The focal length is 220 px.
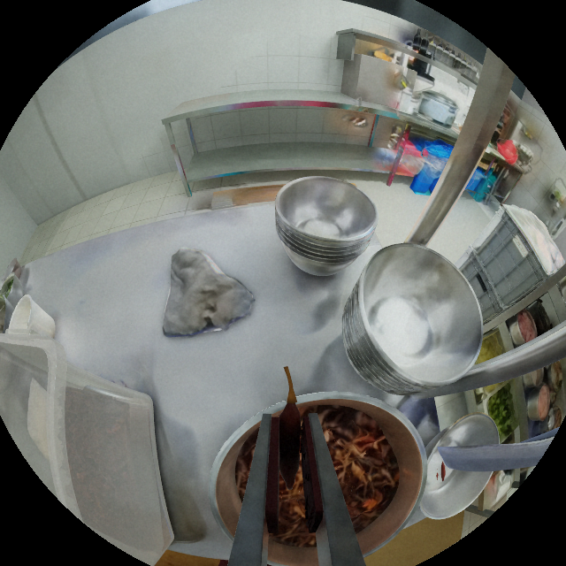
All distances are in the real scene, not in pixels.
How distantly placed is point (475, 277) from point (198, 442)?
1243 mm

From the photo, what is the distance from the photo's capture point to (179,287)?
1.134 feet

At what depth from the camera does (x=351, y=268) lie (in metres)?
0.387

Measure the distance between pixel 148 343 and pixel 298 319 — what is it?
0.851 ft

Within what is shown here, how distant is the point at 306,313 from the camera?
341 millimetres

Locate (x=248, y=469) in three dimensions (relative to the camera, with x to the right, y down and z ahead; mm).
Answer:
(-41, 217, 182)

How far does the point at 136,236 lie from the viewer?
17.13 inches

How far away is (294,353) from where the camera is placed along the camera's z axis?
30.8 cm

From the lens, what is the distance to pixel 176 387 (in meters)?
0.273

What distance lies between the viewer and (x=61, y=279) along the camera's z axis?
37.0 cm

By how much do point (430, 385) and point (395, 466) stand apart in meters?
0.140

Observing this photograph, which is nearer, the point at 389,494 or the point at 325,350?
the point at 389,494

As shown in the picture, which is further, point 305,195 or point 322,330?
point 305,195

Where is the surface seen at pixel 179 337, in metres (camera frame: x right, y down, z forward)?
(-0.168, 0.089, 0.316)

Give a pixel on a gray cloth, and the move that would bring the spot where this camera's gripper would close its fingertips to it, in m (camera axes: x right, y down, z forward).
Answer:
(210, 294), offset (-0.118, -0.045, 0.255)

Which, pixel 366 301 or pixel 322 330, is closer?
pixel 366 301

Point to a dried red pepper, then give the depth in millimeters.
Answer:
[289, 441], 70 millimeters

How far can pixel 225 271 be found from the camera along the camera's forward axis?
1.253 ft

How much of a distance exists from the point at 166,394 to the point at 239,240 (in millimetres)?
312

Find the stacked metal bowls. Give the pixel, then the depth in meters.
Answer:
[353,210], 0.339 meters
